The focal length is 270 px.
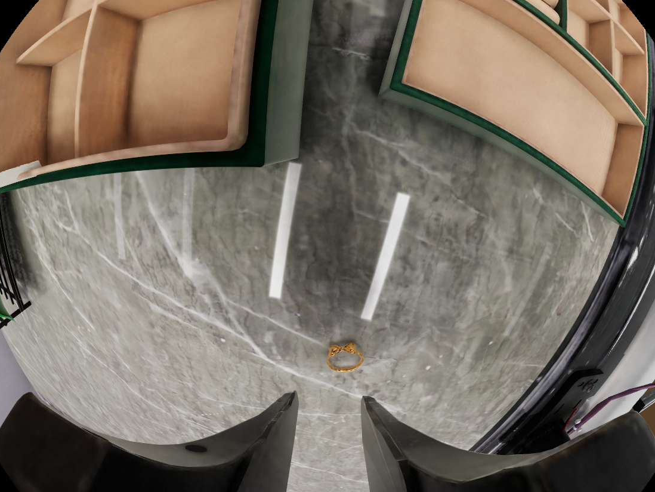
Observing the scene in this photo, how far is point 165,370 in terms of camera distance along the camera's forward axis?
15.8 cm

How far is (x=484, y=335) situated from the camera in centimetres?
13.9

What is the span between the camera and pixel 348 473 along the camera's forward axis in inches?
8.34

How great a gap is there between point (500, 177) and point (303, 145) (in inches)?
3.61

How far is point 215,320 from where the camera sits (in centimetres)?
13.8

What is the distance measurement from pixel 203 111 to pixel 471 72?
11.5 cm

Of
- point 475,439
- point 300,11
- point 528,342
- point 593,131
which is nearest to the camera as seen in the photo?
point 300,11

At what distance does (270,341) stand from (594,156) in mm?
220

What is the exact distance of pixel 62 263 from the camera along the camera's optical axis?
0.130 m

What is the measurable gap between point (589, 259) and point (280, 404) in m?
0.204

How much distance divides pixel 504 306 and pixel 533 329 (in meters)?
0.041

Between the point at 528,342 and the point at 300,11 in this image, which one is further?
the point at 528,342

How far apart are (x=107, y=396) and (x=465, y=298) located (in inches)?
13.62

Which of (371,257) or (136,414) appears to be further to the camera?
(136,414)

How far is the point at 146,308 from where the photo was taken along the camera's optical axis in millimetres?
138

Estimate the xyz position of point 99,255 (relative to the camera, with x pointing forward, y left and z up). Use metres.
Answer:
(0.126, 0.144, -0.004)

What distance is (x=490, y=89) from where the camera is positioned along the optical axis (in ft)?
0.293

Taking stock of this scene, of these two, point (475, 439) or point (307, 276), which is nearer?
point (307, 276)

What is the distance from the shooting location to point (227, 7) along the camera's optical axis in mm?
77

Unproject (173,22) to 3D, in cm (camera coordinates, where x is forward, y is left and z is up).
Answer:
(7.7, 6.9, 10.2)

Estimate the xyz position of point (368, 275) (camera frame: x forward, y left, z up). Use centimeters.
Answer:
(12.5, -2.0, -1.4)

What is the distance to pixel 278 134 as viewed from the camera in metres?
0.063

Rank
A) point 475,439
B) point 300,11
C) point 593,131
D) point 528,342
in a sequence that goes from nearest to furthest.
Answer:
point 300,11, point 593,131, point 528,342, point 475,439
